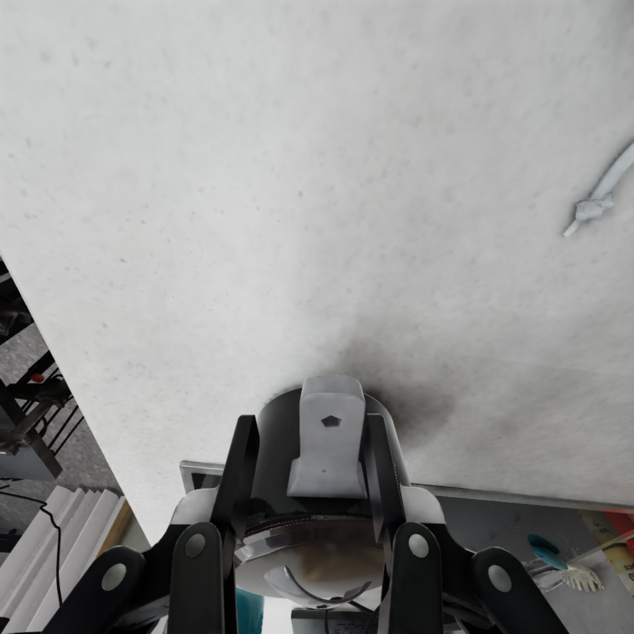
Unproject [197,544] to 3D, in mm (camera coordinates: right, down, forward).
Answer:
(-32, 60, 75)

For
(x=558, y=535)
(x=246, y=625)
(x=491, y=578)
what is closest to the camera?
(x=491, y=578)

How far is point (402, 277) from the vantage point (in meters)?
0.15

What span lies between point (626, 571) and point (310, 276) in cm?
51.4

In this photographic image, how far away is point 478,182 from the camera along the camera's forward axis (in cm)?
12.1

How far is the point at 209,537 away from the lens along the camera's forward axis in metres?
0.08

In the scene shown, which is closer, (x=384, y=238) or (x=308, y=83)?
(x=308, y=83)

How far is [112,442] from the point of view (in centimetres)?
24.0

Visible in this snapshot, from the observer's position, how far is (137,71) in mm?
102

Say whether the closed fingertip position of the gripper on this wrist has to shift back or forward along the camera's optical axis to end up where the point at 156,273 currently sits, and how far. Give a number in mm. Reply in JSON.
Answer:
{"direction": "forward", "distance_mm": 27}

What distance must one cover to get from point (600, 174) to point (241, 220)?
0.15 meters

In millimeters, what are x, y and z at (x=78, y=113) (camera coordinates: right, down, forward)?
(-93, -79, 109)

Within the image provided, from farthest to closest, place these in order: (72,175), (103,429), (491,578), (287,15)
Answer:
(103,429)
(72,175)
(287,15)
(491,578)

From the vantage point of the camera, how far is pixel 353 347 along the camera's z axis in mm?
175

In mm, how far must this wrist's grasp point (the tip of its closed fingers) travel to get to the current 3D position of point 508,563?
73

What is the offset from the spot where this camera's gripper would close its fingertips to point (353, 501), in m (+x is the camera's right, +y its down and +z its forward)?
(0.019, 0.040, 0.009)

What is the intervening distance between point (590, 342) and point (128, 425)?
32.9 centimetres

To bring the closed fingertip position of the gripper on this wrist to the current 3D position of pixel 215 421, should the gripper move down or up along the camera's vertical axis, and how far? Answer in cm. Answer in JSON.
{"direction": "down", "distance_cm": 3.6}

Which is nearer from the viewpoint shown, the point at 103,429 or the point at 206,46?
the point at 206,46

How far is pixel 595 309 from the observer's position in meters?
0.15

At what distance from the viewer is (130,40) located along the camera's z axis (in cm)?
9.7

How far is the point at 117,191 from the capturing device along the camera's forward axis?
0.412 feet

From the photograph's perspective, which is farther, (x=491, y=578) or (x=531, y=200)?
(x=531, y=200)

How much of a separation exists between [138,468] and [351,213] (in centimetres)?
29.7

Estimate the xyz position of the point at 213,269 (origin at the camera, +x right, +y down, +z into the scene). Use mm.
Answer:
(-54, -25, 146)
